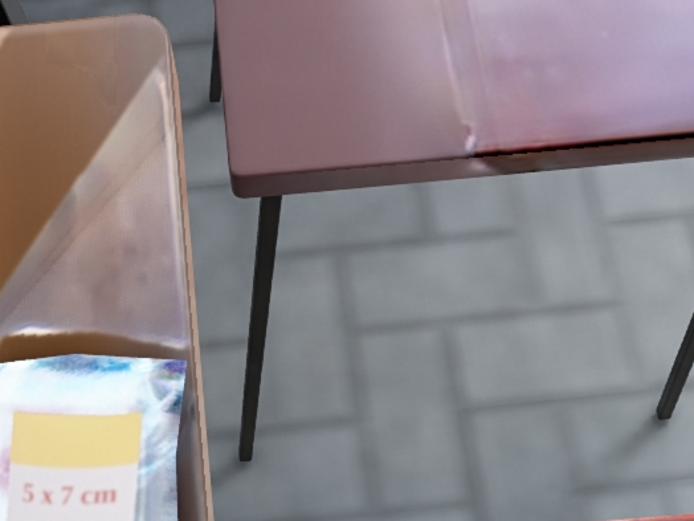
[request] From the camera, how far is the point at x=201, y=49 in centimeters? No need to be exact.
[reply] 118 cm.
[request] The point at x=468, y=476 closer than the point at x=299, y=110?
[reply] Nope.
[request] what is distance of the point at x=296, y=492 to the camera
I need it in centimeters. No need to be exact.
[reply] 97 cm.
[request] Does the point at x=514, y=287 fall at a range of less than 200 cm from the camera?
[reply] Yep.
[request] Find which of the point at x=191, y=5 and the point at x=29, y=435 lies farther from the camera.
[reply] The point at x=191, y=5.
[request] How far apart, point to point, are the point at x=29, y=435 and the point at x=299, y=110 in centimeters? No need to be exact.
[reply] 31 cm.
